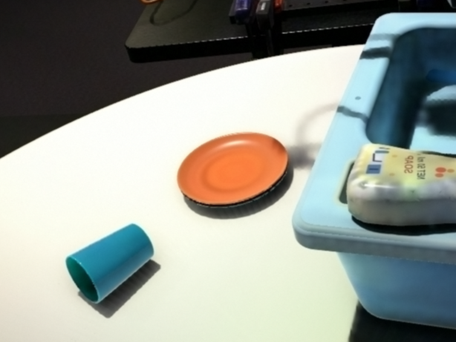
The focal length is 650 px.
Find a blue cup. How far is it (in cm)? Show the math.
Pixel: (109, 270)
Edges: (75, 284), (147, 236)
Apparent span = sqrt((147 - 75)^2 + (284 - 236)^2) = 87 px
True span: about 6.3 cm
Distance from the camera = focal length * true span / apparent span = 650 * 6.3 / 87 = 47.1 cm
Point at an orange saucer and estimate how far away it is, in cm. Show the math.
Pixel: (230, 159)
Edges: (177, 182), (287, 154)
Apparent span = sqrt((287 - 177)^2 + (182 - 154)^2) = 114 px
True span: about 9.7 cm
Distance from the camera = focal length * true span / apparent span = 650 * 9.7 / 114 = 55.3 cm
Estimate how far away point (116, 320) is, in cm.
46.0
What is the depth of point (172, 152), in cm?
61.8
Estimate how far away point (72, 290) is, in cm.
49.0
